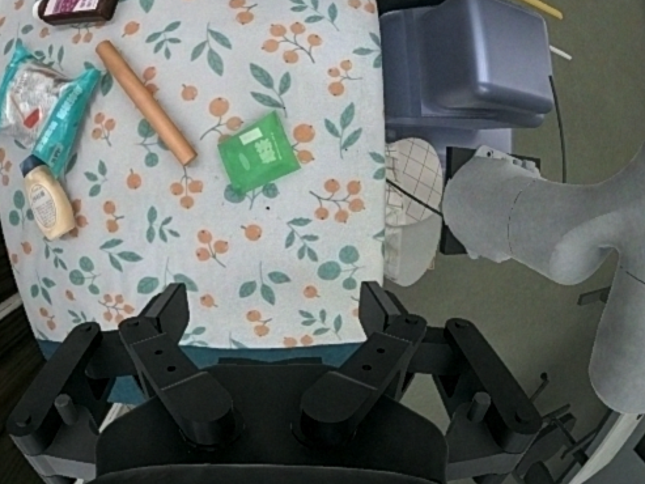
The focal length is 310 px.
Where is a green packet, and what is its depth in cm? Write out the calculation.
Pixel: (247, 172)
Endpoints: (225, 167), (287, 139)
Apparent span = √((287 − 225)² + (167 − 139)²) = 68 px
Actual span ≈ 9.3 cm
Distance = focal length × actual span ÷ apparent span = 310 × 9.3 ÷ 68 = 42.4 cm
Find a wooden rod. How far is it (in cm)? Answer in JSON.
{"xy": [158, 114], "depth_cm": 36.8}
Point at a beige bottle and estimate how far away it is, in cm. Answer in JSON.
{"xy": [41, 178], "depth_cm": 36.8}
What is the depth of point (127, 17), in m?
0.34
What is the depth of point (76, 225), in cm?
43.2
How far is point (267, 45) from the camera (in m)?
0.37
